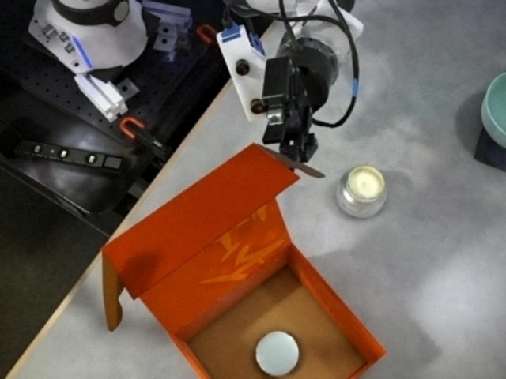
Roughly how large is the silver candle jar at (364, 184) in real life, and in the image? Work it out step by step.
Actual size ≈ 8.8 cm
Edge pixels: (349, 215), (373, 167)
Size in the image = √((373 - 349)² + (215 - 167)²) = 54 px
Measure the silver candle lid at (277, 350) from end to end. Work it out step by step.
Actual size ≈ 6.3 cm
Edge pixels: (277, 331), (277, 376)
Size in the image = 376 - 331 = 45 px
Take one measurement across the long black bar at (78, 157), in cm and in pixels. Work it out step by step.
Actual size ≈ 20.1 cm
Edge pixels: (15, 146), (124, 166)
Size in the image = √((124 - 15)² + (166 - 146)²) = 111 px
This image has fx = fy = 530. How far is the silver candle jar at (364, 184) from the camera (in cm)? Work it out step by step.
Distance = focal length × actual size / size in the image = 530 × 8.8 / 54 = 86.4 cm
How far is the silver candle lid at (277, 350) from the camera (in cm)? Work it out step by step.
Distance = focal length × actual size / size in the image = 530 × 6.3 / 45 = 74.2 cm
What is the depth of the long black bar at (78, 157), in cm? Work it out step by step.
Distance = focal length × actual size / size in the image = 530 × 20.1 / 111 = 96.0 cm
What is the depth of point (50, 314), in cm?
157.1
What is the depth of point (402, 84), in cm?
98.1
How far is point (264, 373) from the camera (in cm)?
78.1
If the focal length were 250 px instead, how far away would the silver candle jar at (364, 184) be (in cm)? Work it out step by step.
Distance = focal length × actual size / size in the image = 250 × 8.8 / 54 = 40.7 cm
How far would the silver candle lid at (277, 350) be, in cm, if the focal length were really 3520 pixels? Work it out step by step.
Distance = focal length × actual size / size in the image = 3520 × 6.3 / 45 = 492.8 cm
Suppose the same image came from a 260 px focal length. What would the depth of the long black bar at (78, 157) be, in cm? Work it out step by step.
Distance = focal length × actual size / size in the image = 260 × 20.1 / 111 = 47.1 cm
